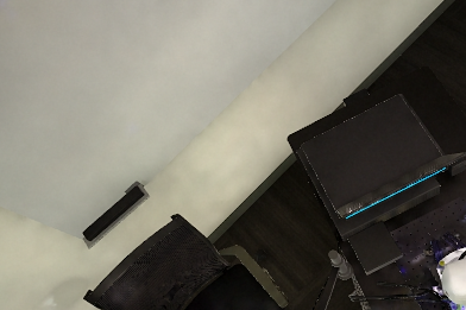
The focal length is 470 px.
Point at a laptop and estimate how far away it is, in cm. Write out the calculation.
Pixel: (363, 150)
Opposite edges: (321, 183), (424, 130)
Apparent size = sqrt((424 - 321)^2 + (183 - 130)^2) = 116 px
Physical size ≈ 37.1 cm
Distance from the camera = focal length * physical size / apparent size = 470 * 37.1 / 116 = 150.3 cm
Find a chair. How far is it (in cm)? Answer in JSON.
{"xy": [241, 308], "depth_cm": 195.3}
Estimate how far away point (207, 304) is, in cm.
200.3
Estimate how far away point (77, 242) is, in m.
1.83
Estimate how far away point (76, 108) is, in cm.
140.6
